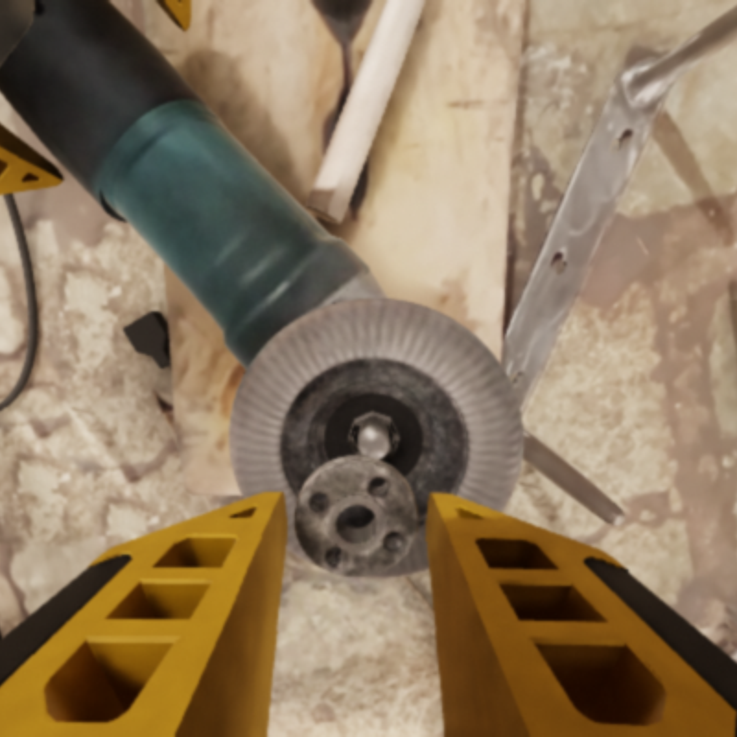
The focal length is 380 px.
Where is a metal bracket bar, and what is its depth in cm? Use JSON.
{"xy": [584, 192], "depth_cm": 31.8}
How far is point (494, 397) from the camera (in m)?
0.112
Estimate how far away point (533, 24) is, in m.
0.303
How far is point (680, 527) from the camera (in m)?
0.366
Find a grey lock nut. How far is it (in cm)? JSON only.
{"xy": [365, 542], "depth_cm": 9.3}
